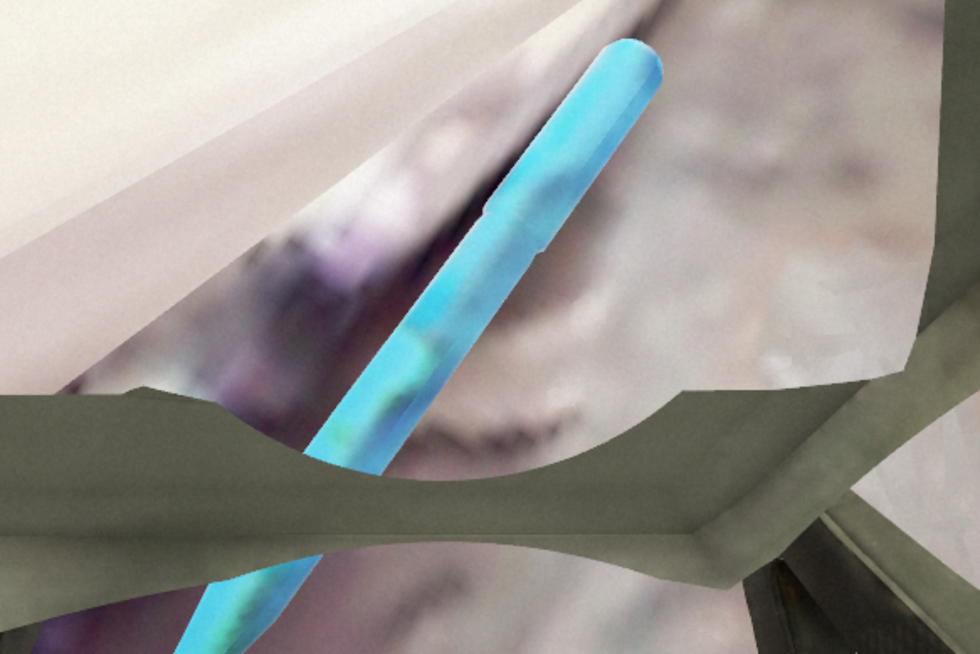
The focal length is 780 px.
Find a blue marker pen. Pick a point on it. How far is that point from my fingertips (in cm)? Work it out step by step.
Where the fingertips would meet: pixel (400, 468), depth ≈ 10.7 cm
Blue marker pen: pixel (432, 345), depth ≈ 11.7 cm
Forward = object depth - fingertip depth = 11.7 - 10.7 = 1.0 cm
Right of the fingertips ≈ 0.4 cm
Down from the fingertips ≈ -1.5 cm
Straight-line distance = √(forward² + right² + down²) = √(1.0² + 0.4² + (-1.5)²) = 1.8 cm
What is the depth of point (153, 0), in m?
0.076
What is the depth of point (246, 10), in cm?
7.7
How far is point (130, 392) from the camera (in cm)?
1.7
